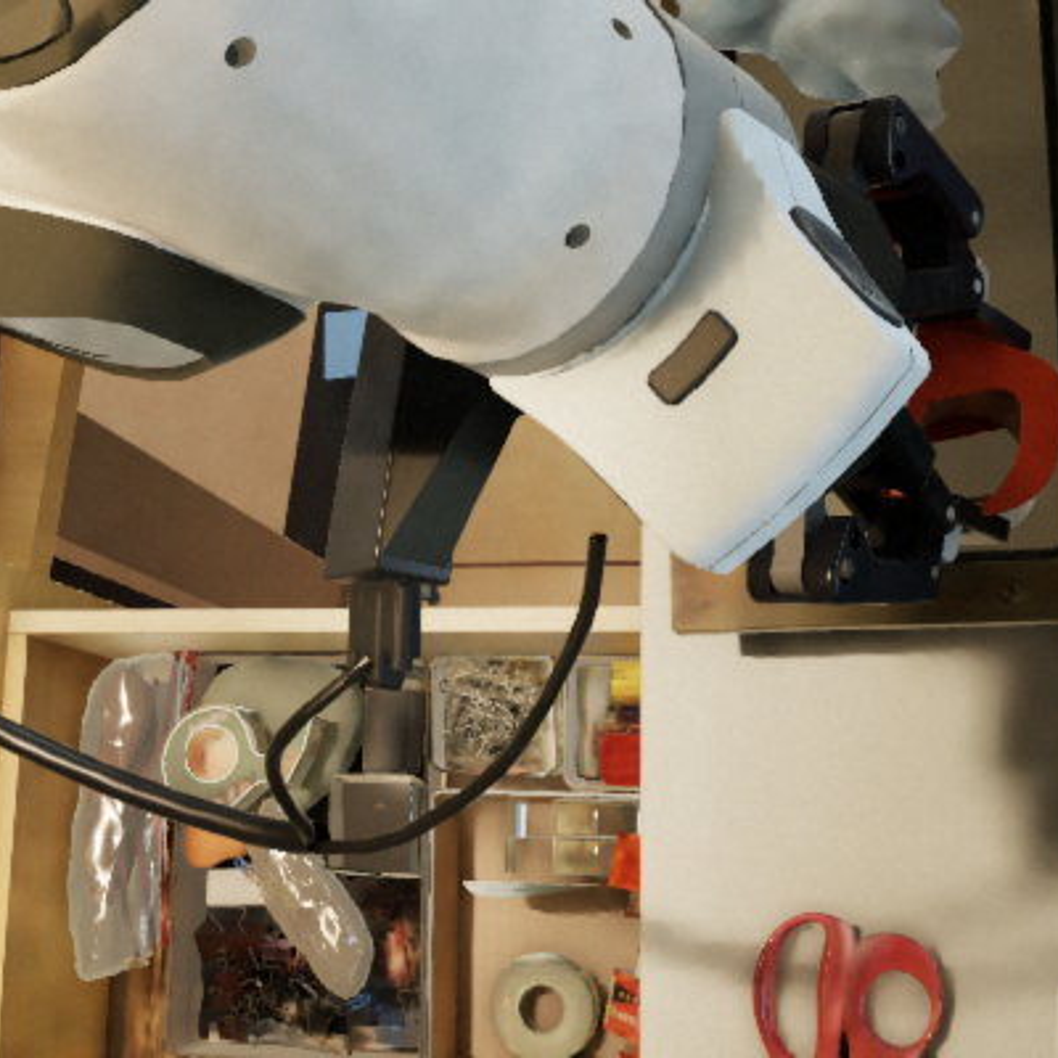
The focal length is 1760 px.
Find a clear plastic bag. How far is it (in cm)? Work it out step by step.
Position in the image: (99, 905)
Edges: (69, 883), (165, 883)
Size in the image = 165 - 69 = 96 px
True size ~ 5.4 cm
Distance = focal length * true size / size in the image = 1760 * 5.4 / 96 = 99.0 cm
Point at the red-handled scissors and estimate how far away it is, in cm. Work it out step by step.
Position in the image: (847, 1003)
Edges: (847, 923), (847, 1039)
Size in the image = 1039 - 923 = 116 px
True size ~ 4.8 cm
Distance = focal length * true size / size in the image = 1760 * 4.8 / 116 = 72.8 cm
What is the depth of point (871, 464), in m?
0.487
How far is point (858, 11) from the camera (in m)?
0.727
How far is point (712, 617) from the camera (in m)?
0.736
